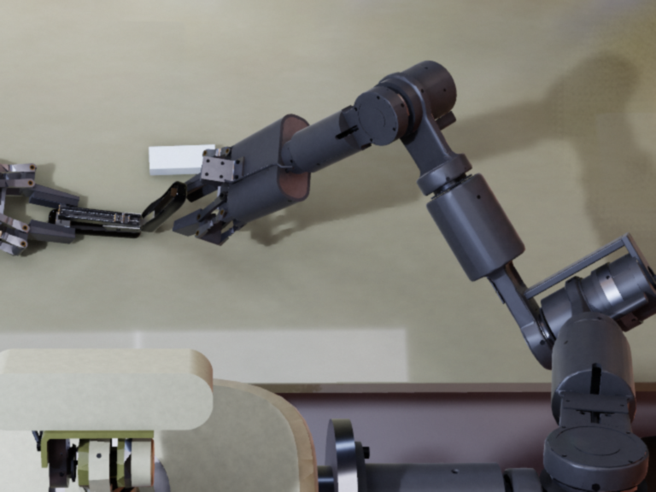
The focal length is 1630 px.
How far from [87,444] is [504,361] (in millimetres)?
876

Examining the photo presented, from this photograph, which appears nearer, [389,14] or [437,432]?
[389,14]

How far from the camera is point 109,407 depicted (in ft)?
3.579

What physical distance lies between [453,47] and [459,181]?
472mm

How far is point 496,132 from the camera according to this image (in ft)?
6.622

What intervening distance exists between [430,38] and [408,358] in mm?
426

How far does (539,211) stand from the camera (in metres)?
1.984

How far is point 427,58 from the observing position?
2.049 m

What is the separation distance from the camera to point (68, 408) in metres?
1.089

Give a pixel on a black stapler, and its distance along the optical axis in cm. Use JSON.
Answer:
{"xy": [156, 214], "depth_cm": 191.0}

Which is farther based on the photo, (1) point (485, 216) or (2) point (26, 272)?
(2) point (26, 272)

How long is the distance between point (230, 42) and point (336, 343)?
0.415m

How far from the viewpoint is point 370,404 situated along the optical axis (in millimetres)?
2659

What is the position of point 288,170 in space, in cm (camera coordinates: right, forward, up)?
(-4.2, 170.9, 7.9)

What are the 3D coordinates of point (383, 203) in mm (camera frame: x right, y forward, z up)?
(68, 1973, 51)

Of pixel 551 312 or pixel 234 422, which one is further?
pixel 551 312

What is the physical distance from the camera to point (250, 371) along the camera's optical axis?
188.6cm

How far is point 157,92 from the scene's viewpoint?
2006mm
